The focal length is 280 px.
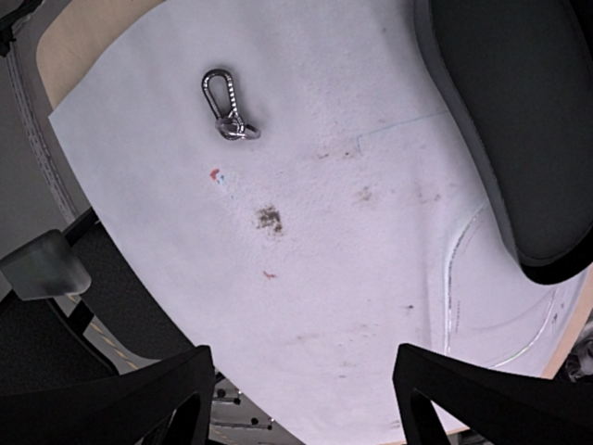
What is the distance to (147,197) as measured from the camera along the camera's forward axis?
0.21m

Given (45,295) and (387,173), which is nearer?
(387,173)

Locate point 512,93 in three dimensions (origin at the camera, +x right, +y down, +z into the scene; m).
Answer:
(0.147, -0.088, 0.137)

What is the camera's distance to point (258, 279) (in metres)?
0.24

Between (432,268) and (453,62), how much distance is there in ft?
0.53

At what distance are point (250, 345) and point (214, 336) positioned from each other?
43 mm

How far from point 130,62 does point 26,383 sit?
33.08 inches

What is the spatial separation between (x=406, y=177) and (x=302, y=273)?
0.378 ft

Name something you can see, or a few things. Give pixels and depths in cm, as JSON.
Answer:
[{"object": "silver keychain hardware", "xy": [251, 128], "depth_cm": 17.3}]

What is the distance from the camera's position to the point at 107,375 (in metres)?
0.65

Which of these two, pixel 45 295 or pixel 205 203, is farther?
pixel 45 295

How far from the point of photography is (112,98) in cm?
17.1

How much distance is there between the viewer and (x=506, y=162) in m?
0.16

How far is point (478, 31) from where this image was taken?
0.401 ft

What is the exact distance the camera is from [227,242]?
227 mm

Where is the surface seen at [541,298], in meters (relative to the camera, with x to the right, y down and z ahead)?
(0.281, 0.087, 0.228)

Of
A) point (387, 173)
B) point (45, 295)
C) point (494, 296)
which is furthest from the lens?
point (45, 295)

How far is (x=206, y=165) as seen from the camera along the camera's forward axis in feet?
0.64
